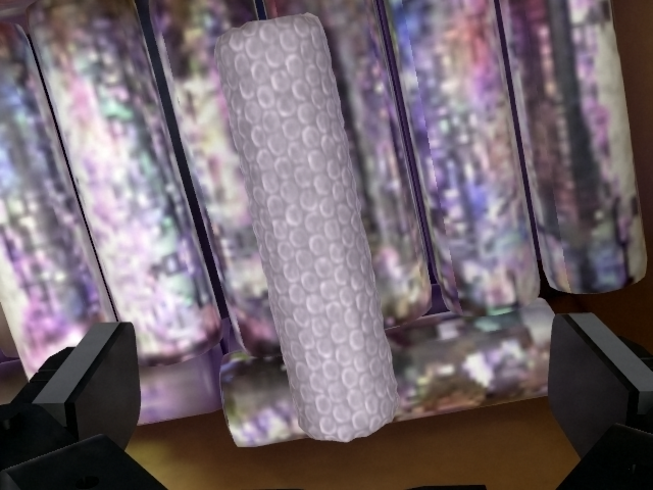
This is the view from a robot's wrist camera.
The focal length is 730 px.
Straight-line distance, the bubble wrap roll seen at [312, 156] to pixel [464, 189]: 118mm.
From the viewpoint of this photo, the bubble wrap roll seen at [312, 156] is 409mm away.
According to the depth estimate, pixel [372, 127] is 465mm from the camera.
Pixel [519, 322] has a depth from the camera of 510mm.
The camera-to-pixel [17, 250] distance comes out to 476mm.
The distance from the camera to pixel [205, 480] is 547mm.
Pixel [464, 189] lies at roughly 475mm from the camera.
